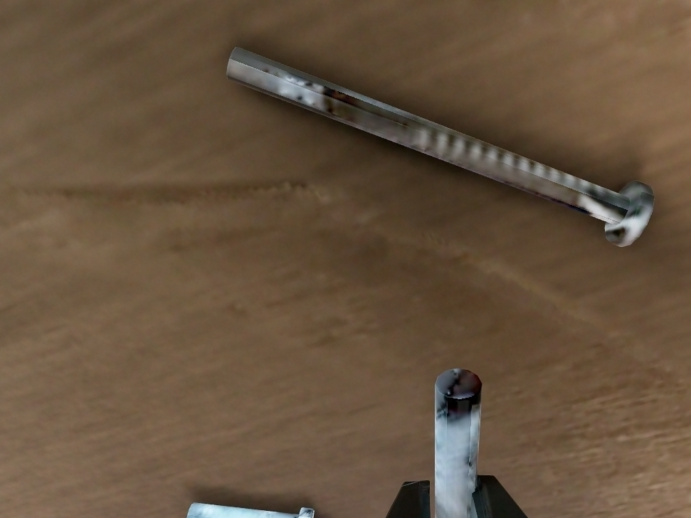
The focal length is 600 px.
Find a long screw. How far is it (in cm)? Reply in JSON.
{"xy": [324, 100], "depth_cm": 10.6}
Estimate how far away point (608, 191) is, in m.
0.115
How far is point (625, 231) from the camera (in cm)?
11.3
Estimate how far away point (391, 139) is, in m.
0.111
